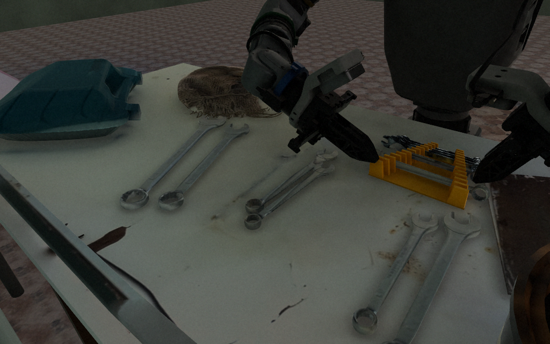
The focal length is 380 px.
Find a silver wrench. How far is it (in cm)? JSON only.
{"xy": [419, 158], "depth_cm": 47.6}
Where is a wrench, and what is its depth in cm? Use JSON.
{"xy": [204, 163], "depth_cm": 51.1}
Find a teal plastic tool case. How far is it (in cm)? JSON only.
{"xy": [30, 112], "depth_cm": 55.8}
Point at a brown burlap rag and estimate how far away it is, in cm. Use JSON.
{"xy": [214, 83], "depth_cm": 71.0}
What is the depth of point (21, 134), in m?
0.56
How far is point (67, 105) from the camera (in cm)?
55.3
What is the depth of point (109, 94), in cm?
60.7
